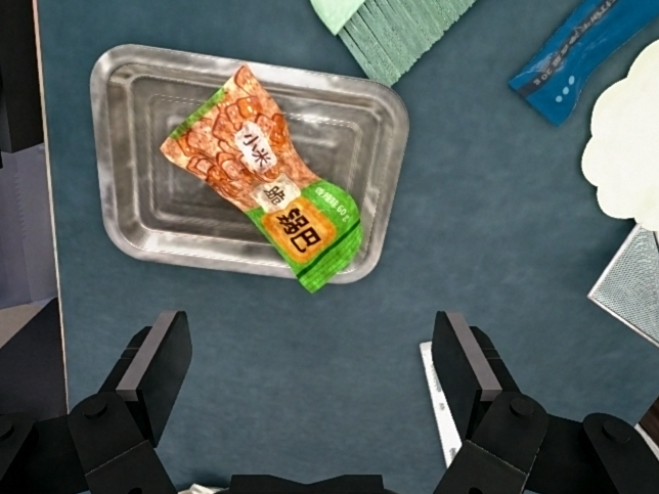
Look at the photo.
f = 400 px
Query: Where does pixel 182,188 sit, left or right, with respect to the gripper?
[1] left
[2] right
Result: [1]
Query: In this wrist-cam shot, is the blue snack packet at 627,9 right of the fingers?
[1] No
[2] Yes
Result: [2]
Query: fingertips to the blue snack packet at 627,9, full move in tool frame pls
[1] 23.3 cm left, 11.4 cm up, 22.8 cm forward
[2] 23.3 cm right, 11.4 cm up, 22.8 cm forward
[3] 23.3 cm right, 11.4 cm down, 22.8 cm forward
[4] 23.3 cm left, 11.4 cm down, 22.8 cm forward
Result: [2]
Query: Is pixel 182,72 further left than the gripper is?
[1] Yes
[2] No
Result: [1]
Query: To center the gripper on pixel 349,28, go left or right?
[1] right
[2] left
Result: [1]
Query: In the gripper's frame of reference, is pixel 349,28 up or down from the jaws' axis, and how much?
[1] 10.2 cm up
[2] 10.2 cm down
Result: [1]
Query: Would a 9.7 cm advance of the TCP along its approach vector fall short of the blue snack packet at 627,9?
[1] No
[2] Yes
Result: [2]
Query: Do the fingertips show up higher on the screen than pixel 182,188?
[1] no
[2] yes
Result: [1]
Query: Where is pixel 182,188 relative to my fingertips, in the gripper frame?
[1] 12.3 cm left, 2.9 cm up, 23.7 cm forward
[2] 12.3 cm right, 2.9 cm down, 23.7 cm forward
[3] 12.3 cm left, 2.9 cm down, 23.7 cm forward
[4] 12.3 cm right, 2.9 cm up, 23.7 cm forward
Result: [3]
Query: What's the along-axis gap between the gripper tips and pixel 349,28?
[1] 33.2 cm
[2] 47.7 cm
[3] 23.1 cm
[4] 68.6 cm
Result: [3]
